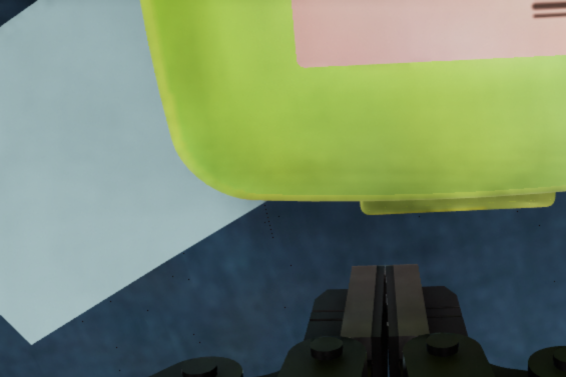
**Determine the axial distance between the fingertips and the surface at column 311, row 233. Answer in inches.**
1.8

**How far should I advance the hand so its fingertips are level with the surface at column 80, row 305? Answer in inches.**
1.8

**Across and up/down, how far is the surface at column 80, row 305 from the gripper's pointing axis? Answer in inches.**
left by 3.2, down by 0.6

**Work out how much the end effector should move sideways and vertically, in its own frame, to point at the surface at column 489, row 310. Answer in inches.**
right by 1.1, down by 0.7

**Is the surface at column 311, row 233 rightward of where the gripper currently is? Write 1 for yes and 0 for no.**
0

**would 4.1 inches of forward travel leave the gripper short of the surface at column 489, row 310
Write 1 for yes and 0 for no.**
0

